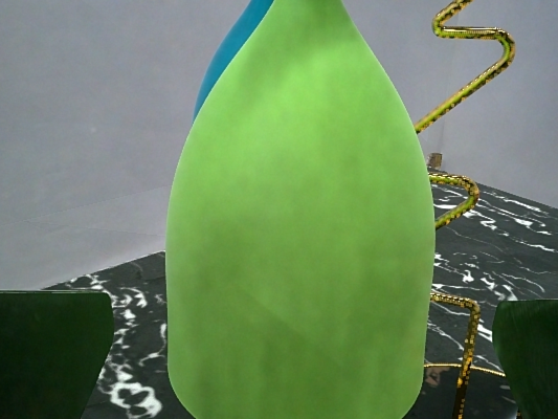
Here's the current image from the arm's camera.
How far away does the green wine glass near (325, 186) sit from the point where this was shot? Report lengths in m. Round it.
Around 0.12 meters.
Which object, point (280, 70) or point (493, 300), has more distance to the camera?
Point (493, 300) is further.
Can you tell how far point (73, 414) is from the camera? Report lengths in m. Round it.
Looks like 0.10 meters.
Judging from the image, how far is point (367, 283) from point (73, 414)? Report lengths in m. Round it.
Approximately 0.07 meters.
What distance separates point (493, 300) from point (374, 179)? Report lengths in m. Round it.
0.39 meters or so.
What depth would a depth sensor at the camera report for point (259, 64)? Report lengths in m. Round it.
0.13 meters, roughly.
please estimate depth for point (3, 349)
Report lengths in m. Round it.
Roughly 0.08 meters.
